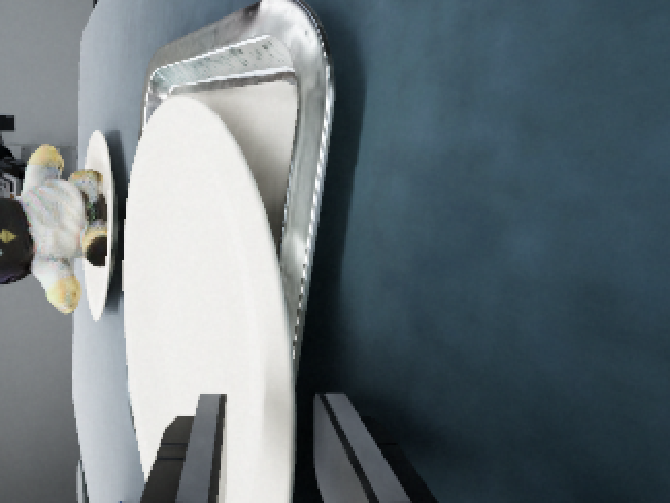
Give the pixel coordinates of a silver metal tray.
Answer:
(299, 52)

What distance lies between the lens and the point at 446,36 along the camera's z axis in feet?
0.284

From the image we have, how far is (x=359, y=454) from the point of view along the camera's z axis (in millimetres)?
83

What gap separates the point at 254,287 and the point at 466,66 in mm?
76

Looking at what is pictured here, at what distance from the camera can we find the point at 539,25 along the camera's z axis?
75 mm

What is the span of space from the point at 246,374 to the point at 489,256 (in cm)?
9.0

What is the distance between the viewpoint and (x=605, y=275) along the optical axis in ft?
0.247

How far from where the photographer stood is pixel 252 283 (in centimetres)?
11.4

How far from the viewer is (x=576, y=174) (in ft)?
0.247

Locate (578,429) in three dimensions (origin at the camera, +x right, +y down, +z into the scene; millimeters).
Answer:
(35, 27, 81)

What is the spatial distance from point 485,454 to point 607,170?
0.057 m

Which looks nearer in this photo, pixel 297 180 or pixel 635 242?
pixel 635 242

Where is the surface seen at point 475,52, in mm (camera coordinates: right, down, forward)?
(25, -41, 83)

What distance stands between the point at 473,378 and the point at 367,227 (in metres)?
0.039

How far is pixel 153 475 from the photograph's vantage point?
0.073 metres

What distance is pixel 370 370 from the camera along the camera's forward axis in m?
0.114

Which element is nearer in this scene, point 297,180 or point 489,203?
point 489,203

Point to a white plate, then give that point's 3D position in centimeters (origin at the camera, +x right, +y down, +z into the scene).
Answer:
(91, 273), at (-30.6, 2.6, 42.2)
